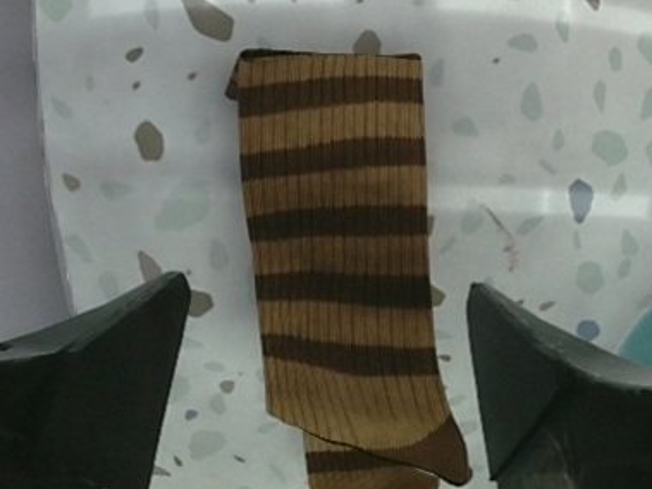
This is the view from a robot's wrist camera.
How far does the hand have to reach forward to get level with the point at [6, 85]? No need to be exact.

4 inches

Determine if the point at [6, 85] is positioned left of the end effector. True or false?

true

